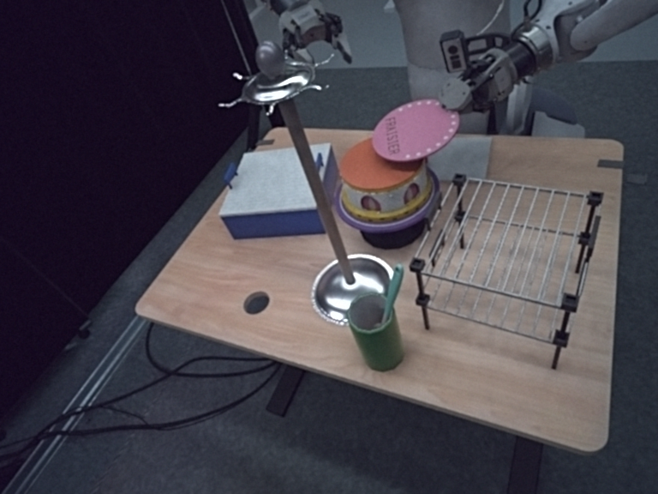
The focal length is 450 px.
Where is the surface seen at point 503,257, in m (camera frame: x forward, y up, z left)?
(0.731, -0.018, -0.286)

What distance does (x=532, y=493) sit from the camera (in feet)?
3.276

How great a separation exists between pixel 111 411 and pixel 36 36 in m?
1.228

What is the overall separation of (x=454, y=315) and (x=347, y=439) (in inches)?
29.30

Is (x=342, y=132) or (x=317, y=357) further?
(x=342, y=132)

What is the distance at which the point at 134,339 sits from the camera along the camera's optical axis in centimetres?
160.6

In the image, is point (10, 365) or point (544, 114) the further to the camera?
point (10, 365)

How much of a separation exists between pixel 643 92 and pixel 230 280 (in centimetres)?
193.0

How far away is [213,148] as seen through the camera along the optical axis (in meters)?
2.195

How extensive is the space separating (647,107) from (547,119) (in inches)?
30.93

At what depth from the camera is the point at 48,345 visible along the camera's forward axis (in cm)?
152.8

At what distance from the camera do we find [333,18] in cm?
71.7

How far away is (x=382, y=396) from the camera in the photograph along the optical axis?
125.4 centimetres

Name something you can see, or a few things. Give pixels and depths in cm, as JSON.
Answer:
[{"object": "pink cake topping", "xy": [392, 135], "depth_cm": 72.1}, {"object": "utensil stand", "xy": [299, 75], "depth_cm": 47.5}, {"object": "rack", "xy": [592, 197], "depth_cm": 57.4}, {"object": "white lid", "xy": [272, 177], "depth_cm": 90.6}]

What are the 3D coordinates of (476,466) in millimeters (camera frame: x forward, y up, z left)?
(1082, -531, -359)

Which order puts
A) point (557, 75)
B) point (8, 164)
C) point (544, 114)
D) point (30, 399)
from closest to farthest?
point (544, 114), point (8, 164), point (30, 399), point (557, 75)

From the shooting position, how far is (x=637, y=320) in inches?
48.16

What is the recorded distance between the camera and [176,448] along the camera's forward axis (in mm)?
1302
